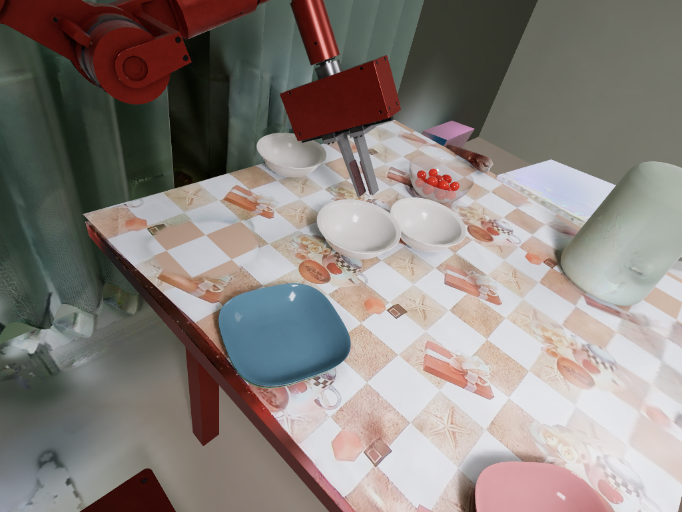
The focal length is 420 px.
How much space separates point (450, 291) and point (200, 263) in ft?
1.268

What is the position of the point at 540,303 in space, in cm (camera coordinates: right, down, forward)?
(32.8, 7.7, 69.2)

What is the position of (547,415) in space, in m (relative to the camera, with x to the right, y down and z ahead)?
(0.260, 0.202, 0.533)

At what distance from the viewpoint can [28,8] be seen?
34.3 cm

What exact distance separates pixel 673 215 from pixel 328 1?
101.0cm

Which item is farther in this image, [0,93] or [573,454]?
[0,93]

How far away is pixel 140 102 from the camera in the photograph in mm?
378

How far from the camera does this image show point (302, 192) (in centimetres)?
80.0

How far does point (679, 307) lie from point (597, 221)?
240 millimetres

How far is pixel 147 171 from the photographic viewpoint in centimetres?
104.2

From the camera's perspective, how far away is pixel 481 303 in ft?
2.178

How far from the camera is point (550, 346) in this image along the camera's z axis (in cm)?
62.4

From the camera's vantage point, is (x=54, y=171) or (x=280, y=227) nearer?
(x=280, y=227)

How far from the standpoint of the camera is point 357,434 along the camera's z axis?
46.7cm

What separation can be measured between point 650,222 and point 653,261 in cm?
6.9

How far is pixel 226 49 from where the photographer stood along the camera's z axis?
43.51 inches

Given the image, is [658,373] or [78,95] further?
[78,95]
